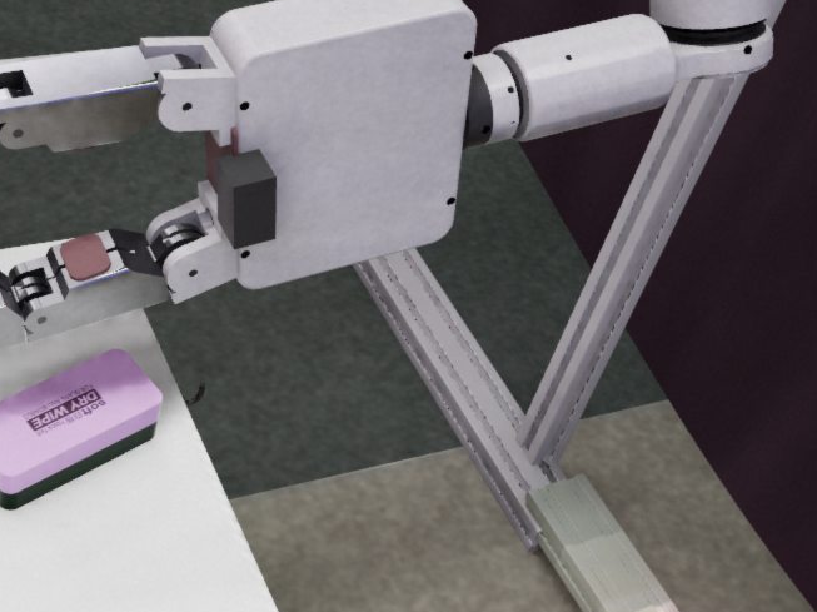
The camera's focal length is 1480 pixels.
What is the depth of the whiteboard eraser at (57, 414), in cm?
82.7
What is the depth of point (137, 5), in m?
2.241
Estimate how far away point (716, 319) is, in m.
1.719
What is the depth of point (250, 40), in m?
0.696
